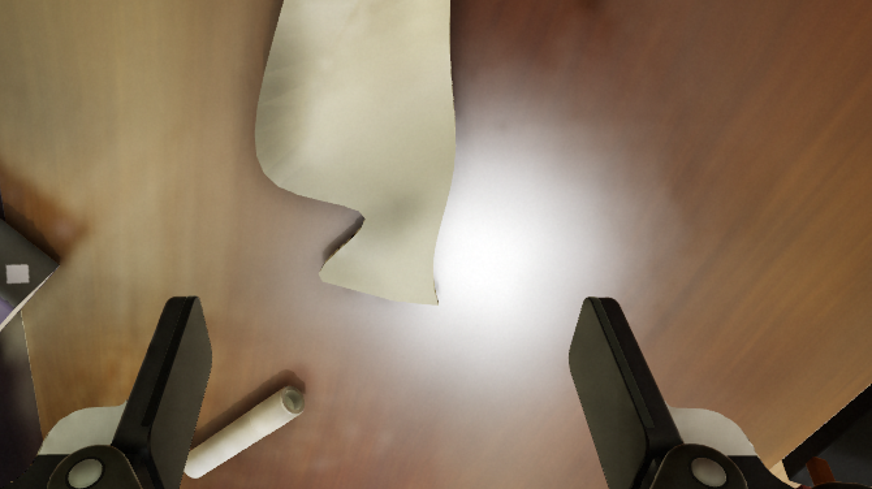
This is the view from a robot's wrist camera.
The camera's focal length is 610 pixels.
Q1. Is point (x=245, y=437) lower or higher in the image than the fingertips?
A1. lower

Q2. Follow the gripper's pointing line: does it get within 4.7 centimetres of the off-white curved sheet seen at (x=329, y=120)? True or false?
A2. true

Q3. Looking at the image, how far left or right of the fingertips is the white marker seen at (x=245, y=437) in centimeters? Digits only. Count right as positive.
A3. -6.2

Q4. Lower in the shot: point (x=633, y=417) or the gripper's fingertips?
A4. point (x=633, y=417)

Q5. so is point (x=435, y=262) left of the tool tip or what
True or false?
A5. false

